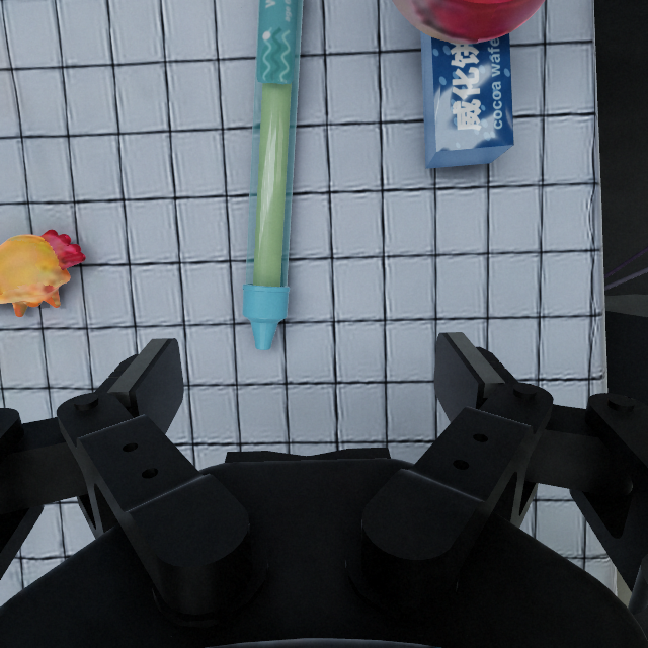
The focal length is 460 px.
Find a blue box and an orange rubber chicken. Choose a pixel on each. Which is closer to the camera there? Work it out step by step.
Blue box: pixel (469, 107), depth ≈ 28.6 cm
Orange rubber chicken: pixel (21, 262), depth ≈ 32.1 cm
Compare the depths: 28.6 < 32.1
Closer to the camera: blue box
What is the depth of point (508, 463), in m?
0.074
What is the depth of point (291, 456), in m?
0.088
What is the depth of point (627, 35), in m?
0.642
